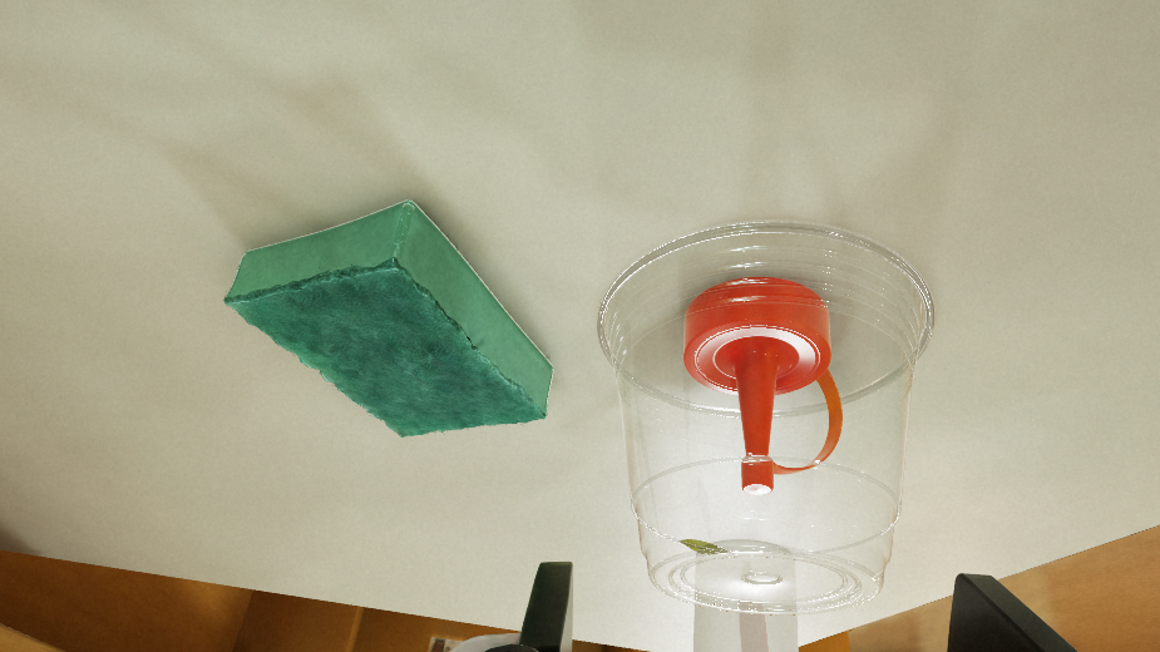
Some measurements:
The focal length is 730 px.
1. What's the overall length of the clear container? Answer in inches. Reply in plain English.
Somewhere around 4.1 inches.
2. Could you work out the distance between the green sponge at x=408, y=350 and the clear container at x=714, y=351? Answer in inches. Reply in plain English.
Around 3.5 inches, point to point.
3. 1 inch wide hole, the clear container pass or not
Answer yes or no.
No
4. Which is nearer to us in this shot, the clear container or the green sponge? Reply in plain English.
The clear container is nearer the lens.
